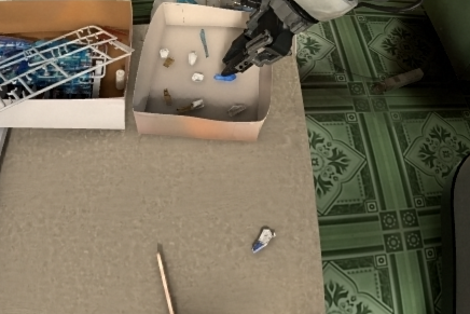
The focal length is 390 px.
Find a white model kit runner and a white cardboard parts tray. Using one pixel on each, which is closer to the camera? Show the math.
White model kit runner: at (126, 50), depth ≈ 51.0 cm
White cardboard parts tray: at (152, 82), depth ≈ 57.2 cm
Compare the depths: 51.0 < 57.2
Answer: white model kit runner
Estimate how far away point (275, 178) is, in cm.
49.0
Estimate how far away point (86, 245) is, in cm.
44.8
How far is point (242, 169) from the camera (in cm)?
49.8
